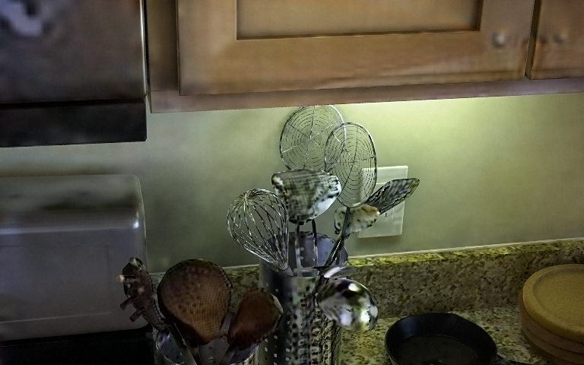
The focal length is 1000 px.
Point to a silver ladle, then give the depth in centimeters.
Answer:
(356, 304), 118.4 centimeters

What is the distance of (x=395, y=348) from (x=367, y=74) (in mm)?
570

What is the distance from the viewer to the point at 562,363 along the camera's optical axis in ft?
4.682

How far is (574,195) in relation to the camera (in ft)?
5.016

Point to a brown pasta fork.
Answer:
(141,288)

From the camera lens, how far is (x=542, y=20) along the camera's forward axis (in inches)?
40.03

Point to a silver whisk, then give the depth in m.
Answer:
(284, 269), 1.354 m

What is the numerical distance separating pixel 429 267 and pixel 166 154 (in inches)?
17.07

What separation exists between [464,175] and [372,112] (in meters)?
0.182

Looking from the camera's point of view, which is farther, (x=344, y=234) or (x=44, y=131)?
(x=344, y=234)

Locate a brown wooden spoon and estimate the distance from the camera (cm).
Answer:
(250, 322), 118.6 cm

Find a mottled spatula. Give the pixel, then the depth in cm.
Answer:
(365, 220), 132.7 cm

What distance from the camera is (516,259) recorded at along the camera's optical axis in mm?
1530

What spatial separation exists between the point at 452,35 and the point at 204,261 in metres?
0.387

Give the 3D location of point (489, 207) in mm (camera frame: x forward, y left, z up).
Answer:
(1509, -297, -38)

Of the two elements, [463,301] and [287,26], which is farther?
[463,301]

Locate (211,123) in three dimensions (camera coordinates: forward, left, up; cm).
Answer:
(135.7, 11.0, 8.0)

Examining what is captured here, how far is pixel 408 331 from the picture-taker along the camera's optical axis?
147.7 centimetres

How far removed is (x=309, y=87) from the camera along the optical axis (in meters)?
1.001

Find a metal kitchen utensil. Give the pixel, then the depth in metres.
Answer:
[297,188], 1.326 metres

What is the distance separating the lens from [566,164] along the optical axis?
1.500m

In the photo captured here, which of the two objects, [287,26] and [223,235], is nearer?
[287,26]

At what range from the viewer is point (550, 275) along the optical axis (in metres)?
1.518
